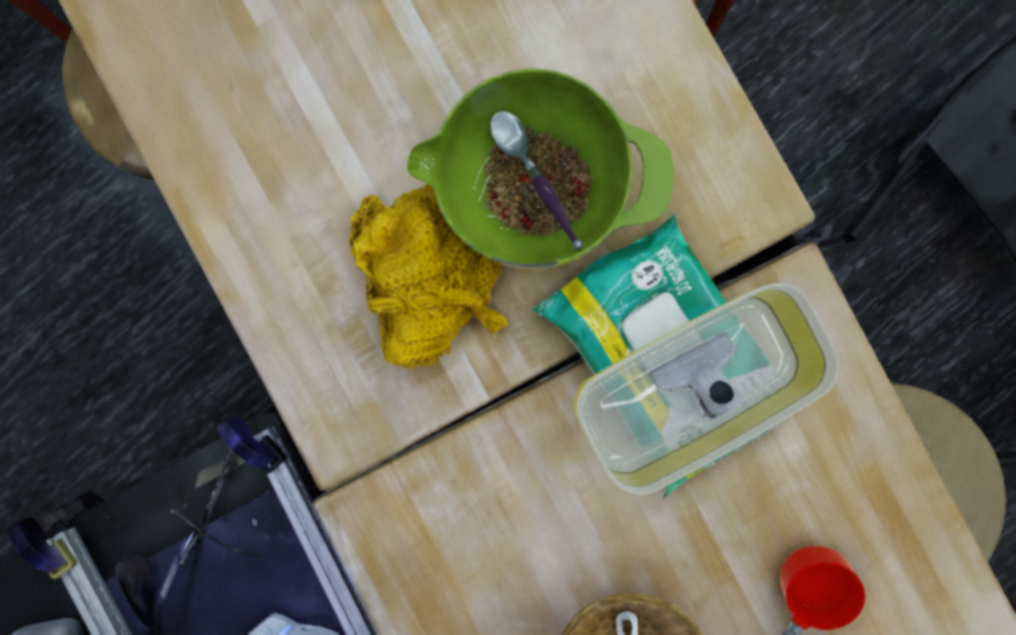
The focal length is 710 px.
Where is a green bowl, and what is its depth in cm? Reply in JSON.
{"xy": [557, 115], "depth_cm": 72.2}
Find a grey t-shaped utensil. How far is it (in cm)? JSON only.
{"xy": [703, 367], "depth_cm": 66.9}
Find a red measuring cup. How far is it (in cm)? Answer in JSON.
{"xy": [818, 580], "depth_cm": 72.0}
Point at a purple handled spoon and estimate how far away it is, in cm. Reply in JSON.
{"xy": [508, 142], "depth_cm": 72.0}
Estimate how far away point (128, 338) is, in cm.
175.2
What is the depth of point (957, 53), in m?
1.695
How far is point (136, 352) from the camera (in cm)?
175.0
